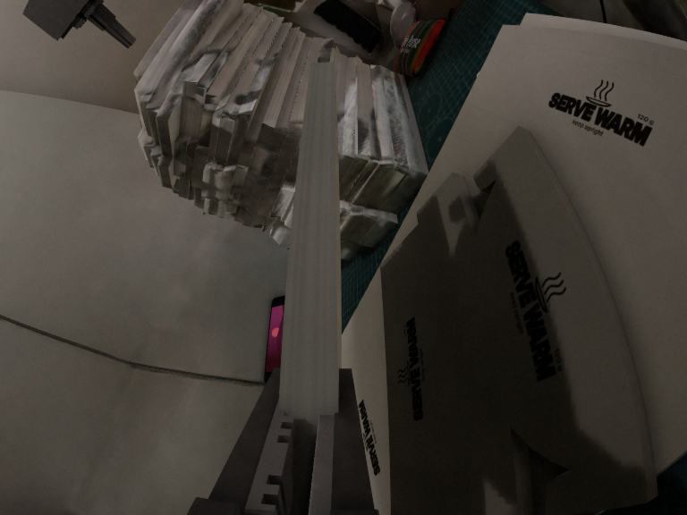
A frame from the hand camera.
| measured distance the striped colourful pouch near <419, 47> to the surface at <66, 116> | 34.4 inches |
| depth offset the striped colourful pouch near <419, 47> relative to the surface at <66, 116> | -10.5 inches |
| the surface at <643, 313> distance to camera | 3.9 inches |
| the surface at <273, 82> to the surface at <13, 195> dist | 25.7 inches |
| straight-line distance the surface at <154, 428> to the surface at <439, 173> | 20.7 inches |
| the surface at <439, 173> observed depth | 10.8 inches |
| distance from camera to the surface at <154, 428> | 16.8 inches |
